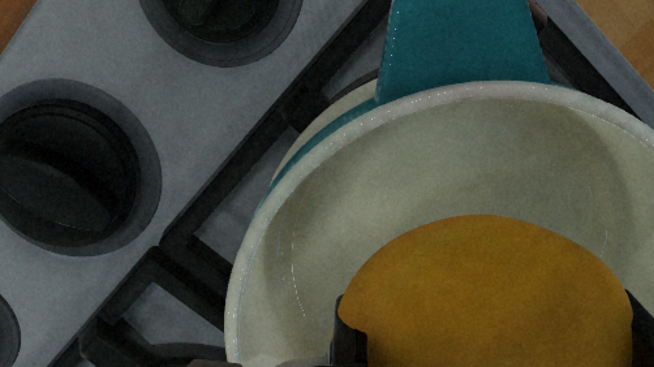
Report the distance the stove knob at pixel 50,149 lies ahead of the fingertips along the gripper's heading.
0.071m.

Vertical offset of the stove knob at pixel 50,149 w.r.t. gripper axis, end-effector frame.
0.026m up.

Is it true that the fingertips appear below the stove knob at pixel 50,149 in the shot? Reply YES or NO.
YES.

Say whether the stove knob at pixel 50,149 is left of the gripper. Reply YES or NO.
YES.

